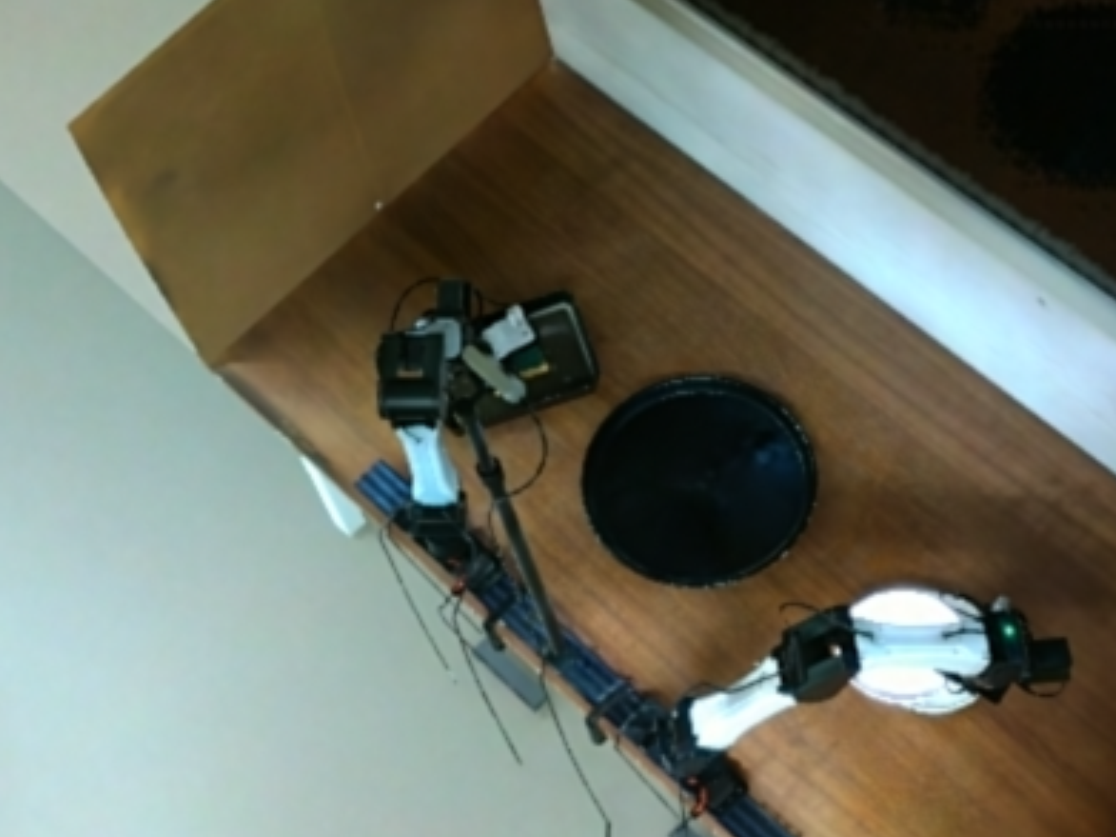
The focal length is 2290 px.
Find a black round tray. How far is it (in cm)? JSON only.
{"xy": [752, 478], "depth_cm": 352.6}
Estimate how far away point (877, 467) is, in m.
3.494
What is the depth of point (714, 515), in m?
3.511
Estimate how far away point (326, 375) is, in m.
3.769
